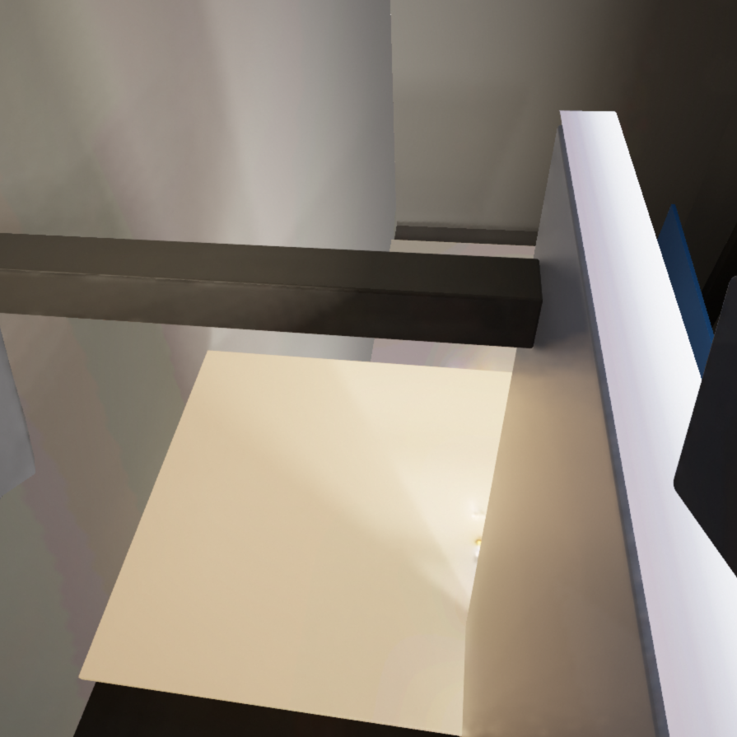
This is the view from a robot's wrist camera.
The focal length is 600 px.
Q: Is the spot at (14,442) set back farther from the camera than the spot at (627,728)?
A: no
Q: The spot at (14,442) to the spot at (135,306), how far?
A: I get 557 millimetres.
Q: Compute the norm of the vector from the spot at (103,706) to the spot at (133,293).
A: Looks like 1165 millimetres.
